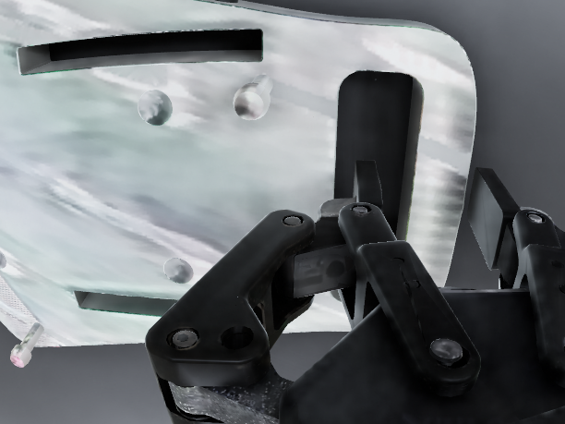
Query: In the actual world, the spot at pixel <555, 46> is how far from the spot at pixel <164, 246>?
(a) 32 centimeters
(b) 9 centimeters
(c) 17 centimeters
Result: c
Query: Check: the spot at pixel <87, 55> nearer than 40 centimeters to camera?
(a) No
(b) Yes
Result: b
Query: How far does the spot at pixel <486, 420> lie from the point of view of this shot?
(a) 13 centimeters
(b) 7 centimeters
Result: b
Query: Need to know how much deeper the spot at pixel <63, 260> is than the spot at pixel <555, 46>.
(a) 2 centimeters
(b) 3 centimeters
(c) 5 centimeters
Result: c
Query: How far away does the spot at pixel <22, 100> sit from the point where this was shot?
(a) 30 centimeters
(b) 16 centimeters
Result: b
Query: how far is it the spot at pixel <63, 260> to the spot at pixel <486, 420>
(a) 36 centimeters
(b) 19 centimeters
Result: b
